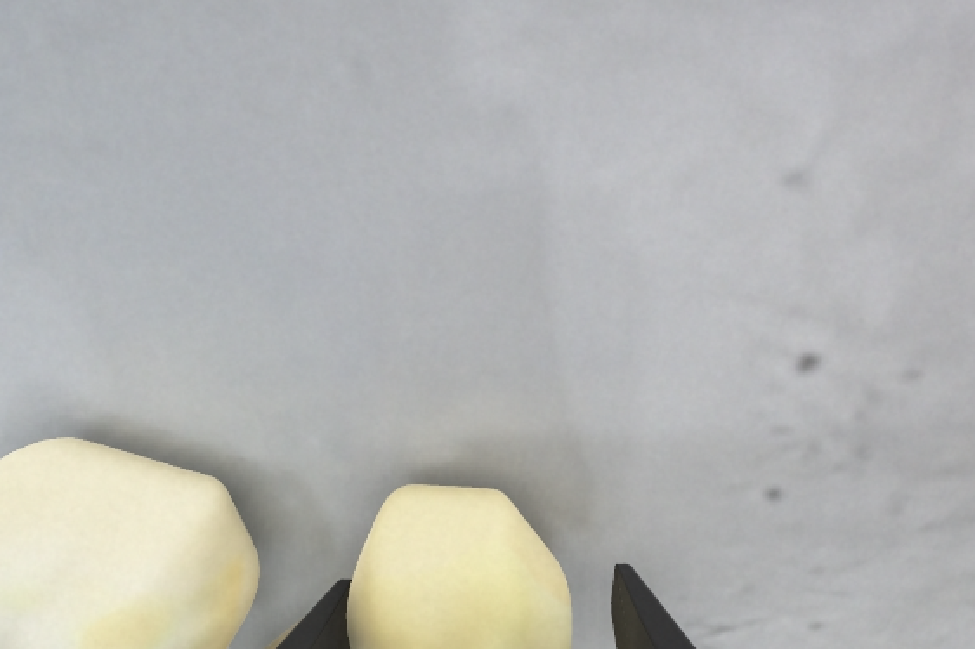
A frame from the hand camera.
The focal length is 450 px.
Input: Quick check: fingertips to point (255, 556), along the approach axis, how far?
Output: 8 millimeters.
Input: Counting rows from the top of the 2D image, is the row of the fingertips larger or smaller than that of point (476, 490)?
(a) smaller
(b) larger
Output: b
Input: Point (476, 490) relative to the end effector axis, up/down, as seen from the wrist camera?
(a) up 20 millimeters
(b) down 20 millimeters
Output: a
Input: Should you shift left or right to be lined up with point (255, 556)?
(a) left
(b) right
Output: a
